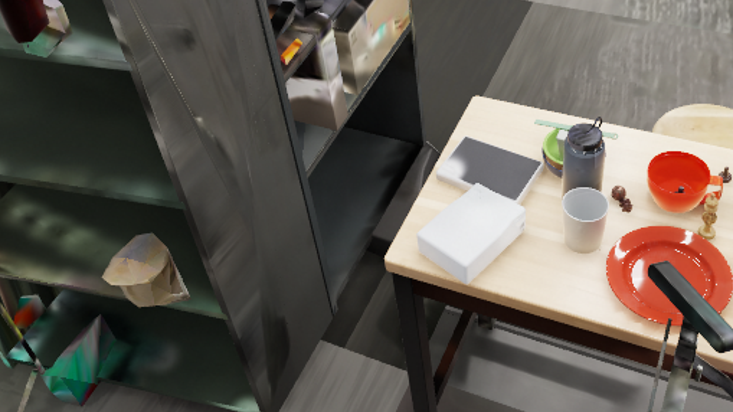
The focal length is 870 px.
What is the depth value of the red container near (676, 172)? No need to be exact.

7ft.

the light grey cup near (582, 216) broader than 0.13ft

Yes.

